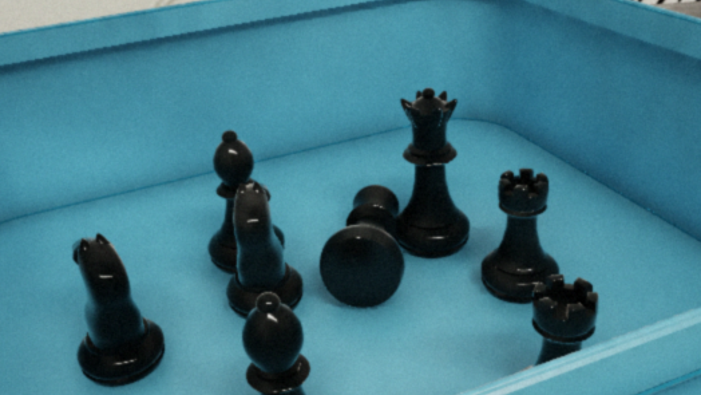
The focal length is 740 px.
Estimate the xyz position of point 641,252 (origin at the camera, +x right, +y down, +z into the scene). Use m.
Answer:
(0.073, 0.014, 0.186)

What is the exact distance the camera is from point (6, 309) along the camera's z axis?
184mm

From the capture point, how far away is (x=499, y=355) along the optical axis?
0.512ft

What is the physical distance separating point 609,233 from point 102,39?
15.0 cm

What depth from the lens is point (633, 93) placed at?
7.73 inches

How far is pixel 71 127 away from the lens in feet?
0.730

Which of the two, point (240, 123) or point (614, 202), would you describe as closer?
point (614, 202)

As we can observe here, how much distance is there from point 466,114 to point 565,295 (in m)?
0.146

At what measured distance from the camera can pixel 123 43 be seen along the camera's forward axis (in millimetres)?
215

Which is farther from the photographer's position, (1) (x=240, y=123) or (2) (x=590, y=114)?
(1) (x=240, y=123)

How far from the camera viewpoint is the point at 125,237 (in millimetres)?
211

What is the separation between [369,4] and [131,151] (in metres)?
0.090

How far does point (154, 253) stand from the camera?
20.2 cm

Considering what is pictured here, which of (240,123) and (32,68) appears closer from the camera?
(32,68)

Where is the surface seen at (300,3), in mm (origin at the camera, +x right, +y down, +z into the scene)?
(-16, -60, 231)

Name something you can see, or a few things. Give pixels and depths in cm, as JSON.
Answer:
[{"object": "black chess rook", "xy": [554, 305], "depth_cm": 12.4}, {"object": "black chess knight", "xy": [113, 354], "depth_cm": 15.3}]

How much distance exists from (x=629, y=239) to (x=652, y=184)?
1.9 centimetres

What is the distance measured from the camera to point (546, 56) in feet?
0.750
